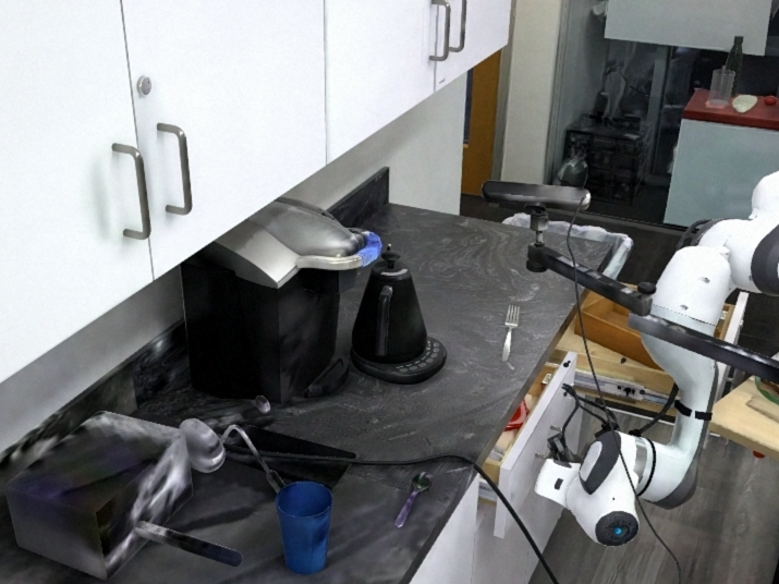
Edge to edge, the black gooseneck kettle at (388, 324) spans about 0.13 m.
The real-world width of the blue cup at (305, 546) is close to 0.07 m.
Ranking the black gooseneck kettle at (388, 324) and the dark grey box at (95, 469) by depth, the farther comes out as the black gooseneck kettle.
In real life, the blue cup at (305, 546) is about 0.13 m long.
